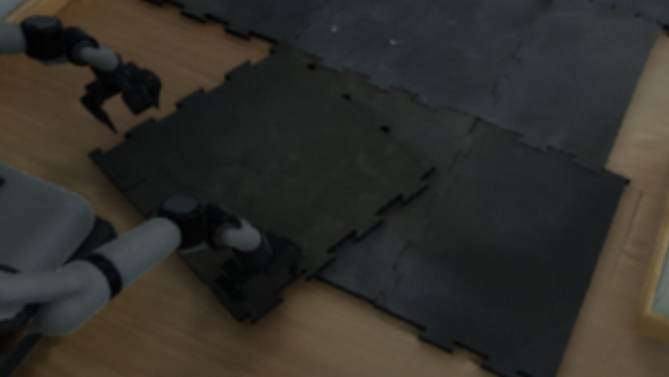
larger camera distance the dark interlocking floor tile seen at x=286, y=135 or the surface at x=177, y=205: the dark interlocking floor tile seen at x=286, y=135
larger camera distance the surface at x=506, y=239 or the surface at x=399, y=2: the surface at x=399, y=2
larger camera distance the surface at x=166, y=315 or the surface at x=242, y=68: the surface at x=242, y=68
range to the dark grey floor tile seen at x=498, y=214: 1.36 m
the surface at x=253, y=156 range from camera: 1.45 m
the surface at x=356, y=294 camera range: 1.29 m
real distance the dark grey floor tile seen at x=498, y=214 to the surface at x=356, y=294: 0.32 m
